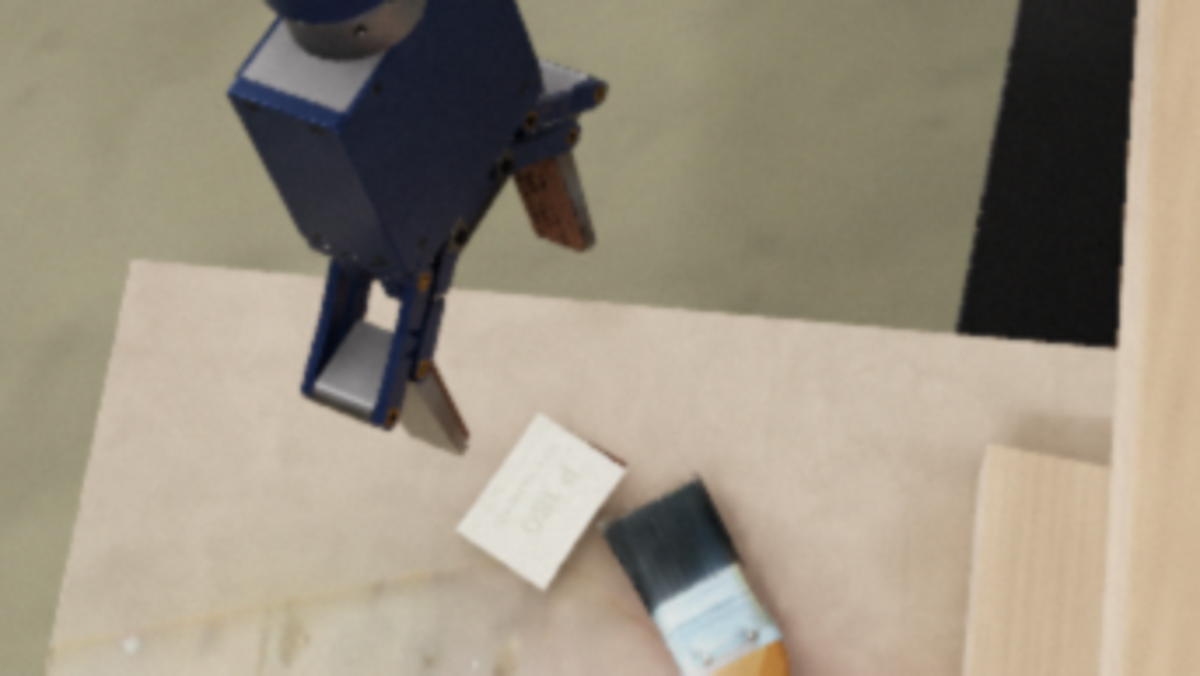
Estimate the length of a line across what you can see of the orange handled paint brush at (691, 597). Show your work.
Actual size ≈ 3.7 cm
Opposite edges: (654, 617), (745, 570)
Apparent size = sqrt((745 - 654)^2 + (617 - 570)^2) = 102 px
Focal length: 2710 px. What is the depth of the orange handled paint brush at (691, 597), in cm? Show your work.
Distance from the camera = focal length * actual size / apparent size = 2710 * 3.7 / 102 = 98.3 cm
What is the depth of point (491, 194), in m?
0.85
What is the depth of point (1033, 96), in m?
1.61
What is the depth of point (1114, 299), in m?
1.55
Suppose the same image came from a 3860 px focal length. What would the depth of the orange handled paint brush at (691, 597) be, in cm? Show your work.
Distance from the camera = focal length * actual size / apparent size = 3860 * 3.7 / 102 = 140.0 cm
